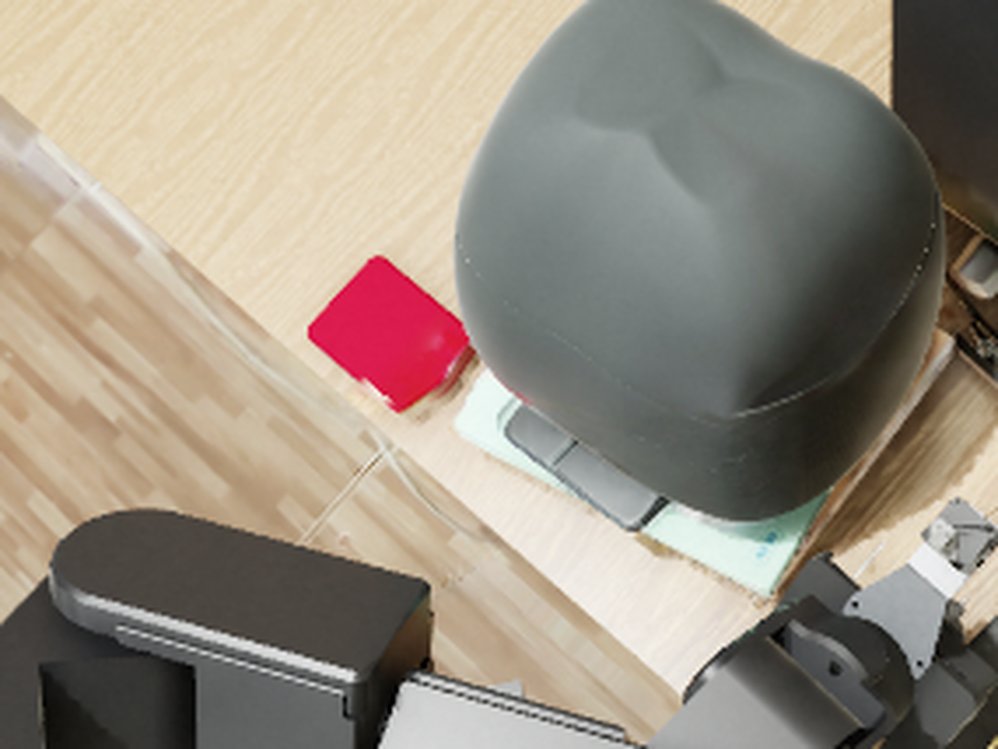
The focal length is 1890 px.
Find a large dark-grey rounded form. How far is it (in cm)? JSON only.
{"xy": [646, 288], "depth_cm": 84.8}
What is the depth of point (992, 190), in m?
0.96
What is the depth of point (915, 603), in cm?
85.5
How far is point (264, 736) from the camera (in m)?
0.82
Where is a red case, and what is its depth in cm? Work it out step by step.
Pixel: (397, 334)
Endpoints: (357, 383), (430, 296)
Apparent size = √((430 − 357)² + (383 − 296)²) = 114 px
Actual size ≈ 6.6 cm
Distance from the camera = focal length × actual size ÷ apparent size = 1890 × 6.6 ÷ 114 = 109.4 cm
